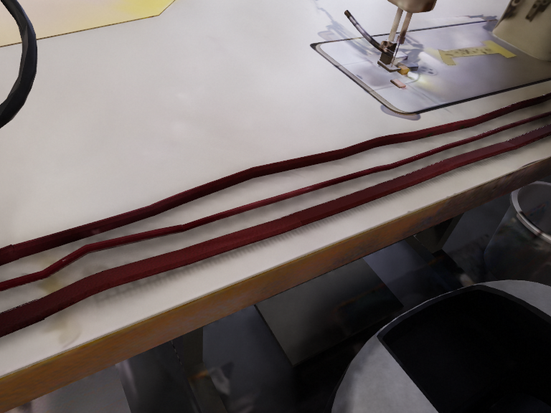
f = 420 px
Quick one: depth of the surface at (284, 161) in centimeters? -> 35.7
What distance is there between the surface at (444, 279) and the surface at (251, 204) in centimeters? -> 102.7
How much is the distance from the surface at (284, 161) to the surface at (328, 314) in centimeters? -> 74.0
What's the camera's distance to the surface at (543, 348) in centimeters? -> 72.3
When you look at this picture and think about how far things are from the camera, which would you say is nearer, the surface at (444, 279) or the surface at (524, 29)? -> surface at (524, 29)
